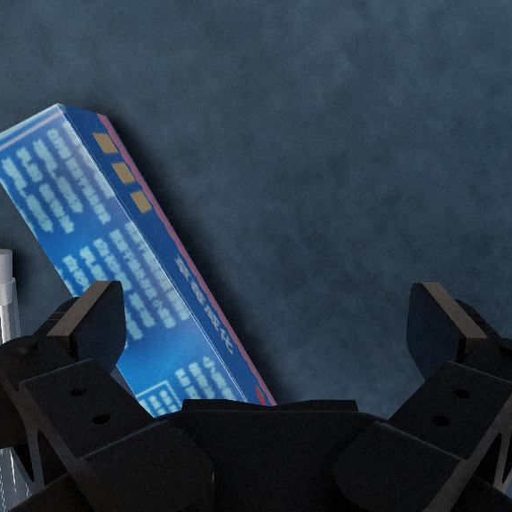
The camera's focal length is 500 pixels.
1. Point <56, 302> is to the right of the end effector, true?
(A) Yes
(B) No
B
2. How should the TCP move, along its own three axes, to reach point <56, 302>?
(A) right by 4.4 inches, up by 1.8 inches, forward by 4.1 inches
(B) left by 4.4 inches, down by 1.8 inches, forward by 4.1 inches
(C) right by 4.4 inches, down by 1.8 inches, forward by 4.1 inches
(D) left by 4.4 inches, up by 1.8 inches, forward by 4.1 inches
B
